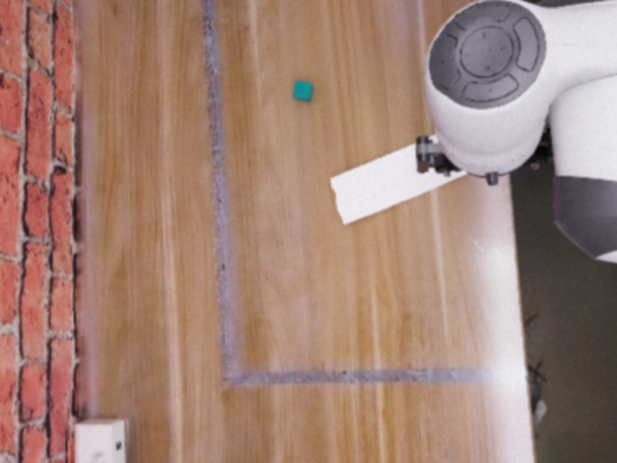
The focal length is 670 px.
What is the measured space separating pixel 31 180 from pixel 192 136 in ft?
0.892

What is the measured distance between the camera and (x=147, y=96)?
118.7 cm

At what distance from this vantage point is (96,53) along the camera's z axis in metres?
1.223

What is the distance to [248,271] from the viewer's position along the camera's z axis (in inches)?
43.70

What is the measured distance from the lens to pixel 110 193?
119.0 cm

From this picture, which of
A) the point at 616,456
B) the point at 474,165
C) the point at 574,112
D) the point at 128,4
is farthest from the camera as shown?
the point at 616,456

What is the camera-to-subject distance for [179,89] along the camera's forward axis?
1.172m

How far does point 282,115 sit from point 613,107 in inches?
29.50

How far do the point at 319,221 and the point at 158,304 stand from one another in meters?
0.315

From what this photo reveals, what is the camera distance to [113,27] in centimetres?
121.8

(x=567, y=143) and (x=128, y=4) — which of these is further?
(x=128, y=4)

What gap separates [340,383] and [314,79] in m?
0.495

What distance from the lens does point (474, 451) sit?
994 millimetres

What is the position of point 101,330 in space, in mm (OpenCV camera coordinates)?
(-361, 173, 1171)

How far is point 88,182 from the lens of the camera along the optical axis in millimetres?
1204

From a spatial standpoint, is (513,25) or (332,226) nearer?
(513,25)

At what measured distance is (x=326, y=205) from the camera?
108.5 cm

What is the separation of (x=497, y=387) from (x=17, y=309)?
29.24 inches

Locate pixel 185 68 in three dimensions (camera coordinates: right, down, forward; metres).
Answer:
(-0.217, -0.286, 1.173)

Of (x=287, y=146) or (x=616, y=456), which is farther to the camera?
(x=616, y=456)

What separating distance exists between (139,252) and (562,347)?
1.180m

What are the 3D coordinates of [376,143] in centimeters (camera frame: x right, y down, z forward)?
(10.9, -14.1, 107.3)

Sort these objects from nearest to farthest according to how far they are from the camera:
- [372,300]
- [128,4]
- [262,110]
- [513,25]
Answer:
1. [513,25]
2. [372,300]
3. [262,110]
4. [128,4]
